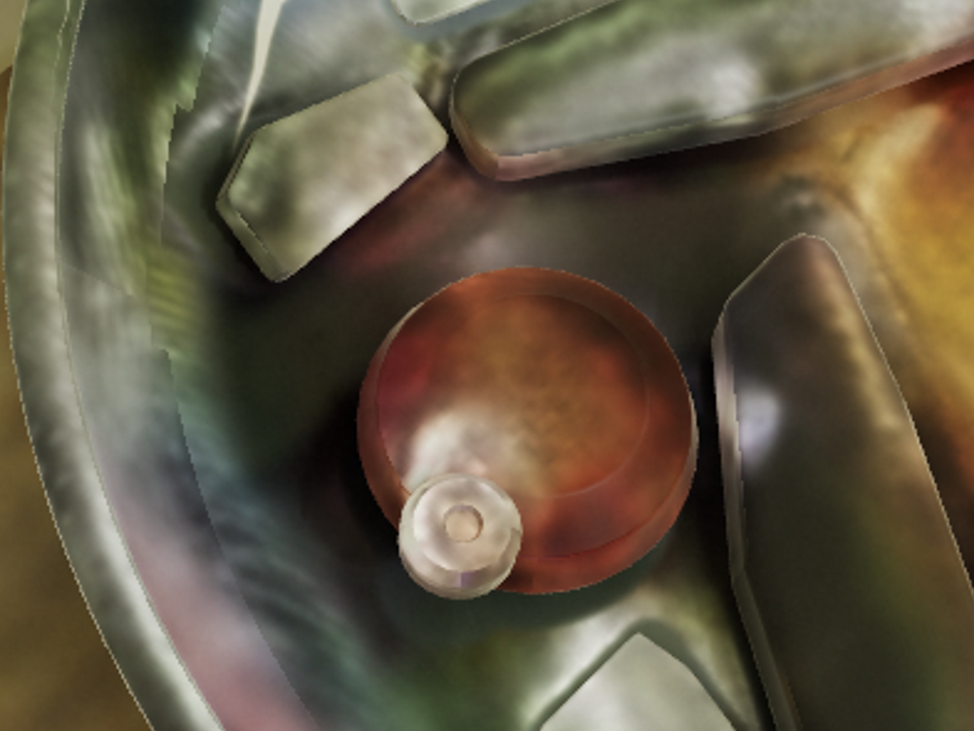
Before I do anything, I need to know how wide the pale angular block at [345, 172] is. In centimetres, please. Format: JSON Answer: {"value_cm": 1.7}
From this photo, how wide is the red dome at [482, 452] in centimetres? Format: JSON Answer: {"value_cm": 4.4}
Now find how far the long grey-green block at [794, 16] is from the red dome at [482, 452]. In centimetres, please. Format: JSON Answer: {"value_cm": 9.2}
Distance of the pale angular block at [345, 172] relative to the dark angular block at [866, 553] in centimetres? Format: JSON Answer: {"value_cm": 9.1}
